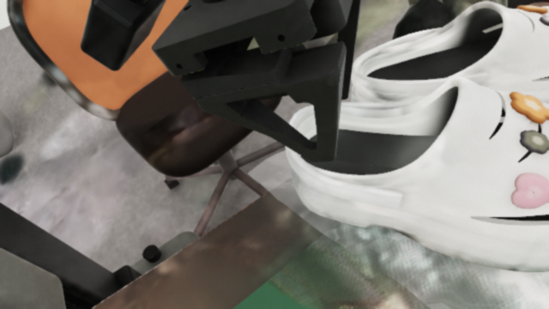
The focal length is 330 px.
- Find the real distance, not the image one, between the spot at (399, 196) and the spot at (102, 281).
[A] 1.008 m [B] 0.674 m
- B
- is the spot at (477, 17) more distant from the lens than the spot at (399, 196)
[A] No [B] Yes
- B
- For the spot at (323, 164) and the spot at (402, 172), how much farther from the camera is the first?
[A] 0.072 m [B] 0.039 m
- A
- Is the spot at (121, 121) farther from the camera than the spot at (102, 281), or is it the other way around?
[A] the spot at (121, 121) [B] the spot at (102, 281)
- A
- What's the camera depth reading for the spot at (392, 152)?
[A] 0.297 m [B] 0.485 m
- A
